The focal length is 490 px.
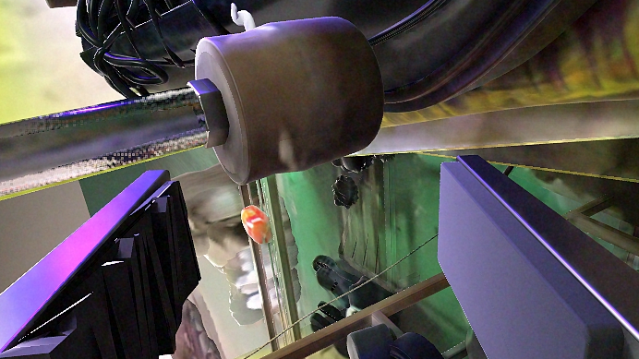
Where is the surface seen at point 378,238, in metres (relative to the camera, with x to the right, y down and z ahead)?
(0.216, 0.217, 1.799)

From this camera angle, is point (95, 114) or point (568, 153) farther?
point (568, 153)

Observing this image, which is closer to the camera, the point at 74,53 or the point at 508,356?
the point at 508,356

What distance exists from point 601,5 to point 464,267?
10.5 centimetres

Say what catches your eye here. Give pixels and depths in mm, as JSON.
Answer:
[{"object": "shoe sole", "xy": [333, 279], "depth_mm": 2033}, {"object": "orange packet", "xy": [263, 232], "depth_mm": 1654}]

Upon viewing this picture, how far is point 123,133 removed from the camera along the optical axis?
0.12 metres

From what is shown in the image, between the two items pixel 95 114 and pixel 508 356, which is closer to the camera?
pixel 508 356

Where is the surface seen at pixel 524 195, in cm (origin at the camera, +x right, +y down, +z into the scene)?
(2.8, 0.2, 6.5)

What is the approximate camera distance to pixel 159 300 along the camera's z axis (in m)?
0.07

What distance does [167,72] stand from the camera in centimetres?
20.3

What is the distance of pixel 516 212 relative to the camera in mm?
60

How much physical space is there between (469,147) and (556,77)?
0.296 ft

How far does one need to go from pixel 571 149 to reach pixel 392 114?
0.602 ft

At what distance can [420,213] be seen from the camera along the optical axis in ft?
5.61

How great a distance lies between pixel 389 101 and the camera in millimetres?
201

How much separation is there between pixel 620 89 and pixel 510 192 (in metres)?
0.10

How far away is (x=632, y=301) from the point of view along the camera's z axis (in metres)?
0.04

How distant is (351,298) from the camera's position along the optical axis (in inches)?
78.57
